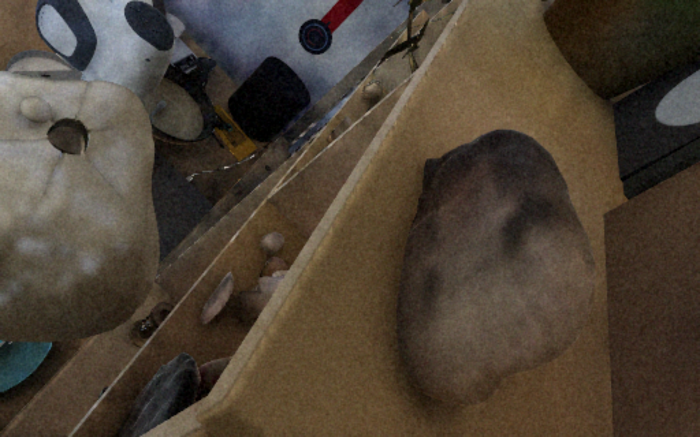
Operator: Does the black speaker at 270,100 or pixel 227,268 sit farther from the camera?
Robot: black speaker at 270,100
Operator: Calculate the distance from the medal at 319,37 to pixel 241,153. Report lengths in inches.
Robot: 13.6
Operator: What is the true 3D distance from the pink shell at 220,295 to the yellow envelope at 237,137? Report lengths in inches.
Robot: 38.2
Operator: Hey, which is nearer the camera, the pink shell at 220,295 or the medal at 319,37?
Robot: pink shell
